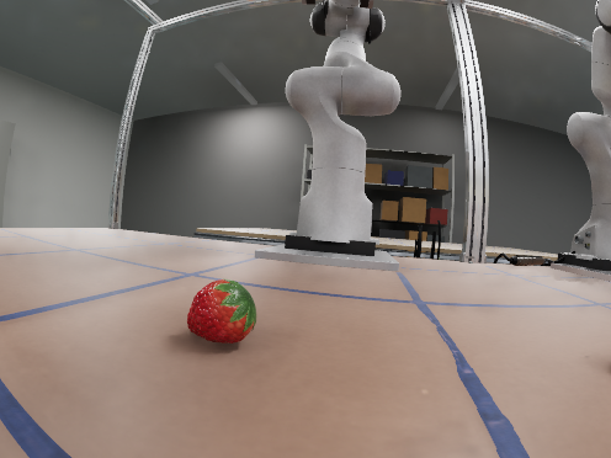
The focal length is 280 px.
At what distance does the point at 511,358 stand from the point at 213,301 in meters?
0.16

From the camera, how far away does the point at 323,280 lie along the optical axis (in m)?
0.33

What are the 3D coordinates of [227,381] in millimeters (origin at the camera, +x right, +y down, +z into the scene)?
(-31, 61, 99)

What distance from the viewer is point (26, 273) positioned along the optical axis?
17.2 centimetres

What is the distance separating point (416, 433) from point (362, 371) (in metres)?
0.05

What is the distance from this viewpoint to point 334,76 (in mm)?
521

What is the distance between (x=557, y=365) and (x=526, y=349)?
0.090 feet

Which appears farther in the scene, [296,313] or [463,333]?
[296,313]

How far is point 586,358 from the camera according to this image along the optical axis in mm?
93

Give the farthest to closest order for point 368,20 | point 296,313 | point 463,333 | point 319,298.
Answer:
point 368,20 → point 319,298 → point 296,313 → point 463,333

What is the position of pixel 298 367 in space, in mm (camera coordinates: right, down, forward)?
(-3, 63, 117)

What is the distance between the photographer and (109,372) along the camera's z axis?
0.08 m

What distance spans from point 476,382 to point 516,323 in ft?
0.39

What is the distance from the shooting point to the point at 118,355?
99 millimetres

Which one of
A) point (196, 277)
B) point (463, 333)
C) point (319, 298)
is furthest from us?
point (196, 277)

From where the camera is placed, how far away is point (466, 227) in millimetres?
649

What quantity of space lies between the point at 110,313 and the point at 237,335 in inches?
3.69

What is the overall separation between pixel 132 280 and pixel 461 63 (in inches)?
35.73

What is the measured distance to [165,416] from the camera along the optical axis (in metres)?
0.07

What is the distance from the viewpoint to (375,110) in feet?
1.79

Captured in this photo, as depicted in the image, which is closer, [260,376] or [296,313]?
[260,376]

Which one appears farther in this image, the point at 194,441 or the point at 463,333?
the point at 463,333

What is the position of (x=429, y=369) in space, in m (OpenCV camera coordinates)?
(0.060, 0.068, 0.115)
